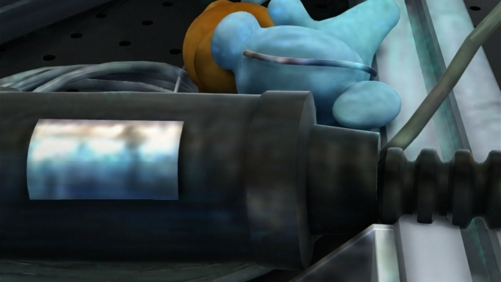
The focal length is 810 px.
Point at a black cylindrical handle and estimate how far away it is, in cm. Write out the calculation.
Pixel: (177, 196)
Edge pixels: (248, 263), (251, 94)
Apparent size = √((251 - 248)² + (263 - 94)²) = 169 px
Physical size ≈ 4.2 cm
Depth = focal length · physical size / apparent size = 810 · 4.2 / 169 = 20.1 cm
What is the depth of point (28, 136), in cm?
20.1
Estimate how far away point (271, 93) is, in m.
0.207
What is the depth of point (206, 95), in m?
0.210
